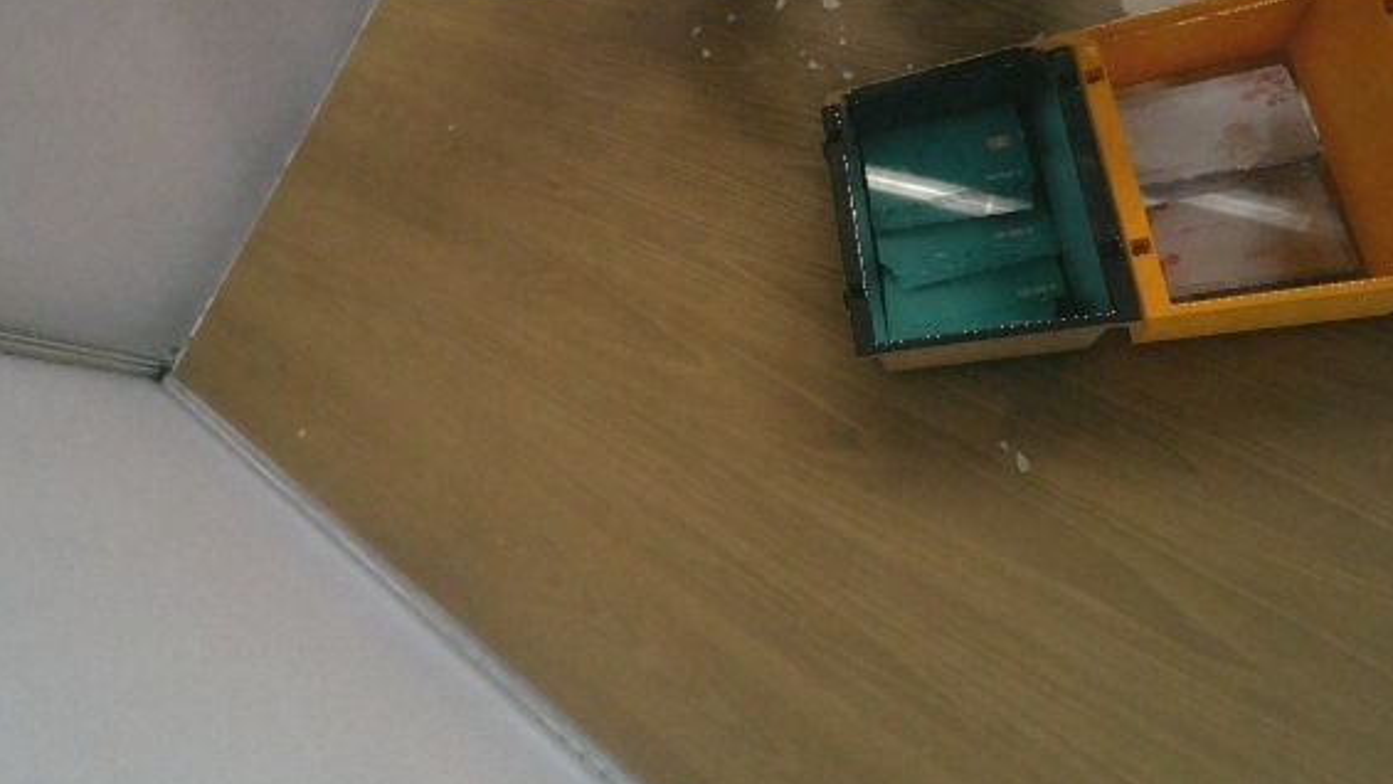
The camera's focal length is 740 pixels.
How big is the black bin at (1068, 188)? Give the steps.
Actual size ≈ 17.5 cm
Edges: (929, 66), (1004, 357)
Size in the image = √((1004 − 929)² + (357 − 66)²) = 301 px
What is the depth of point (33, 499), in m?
0.429
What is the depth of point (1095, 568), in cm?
36.8
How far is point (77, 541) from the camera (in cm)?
41.2
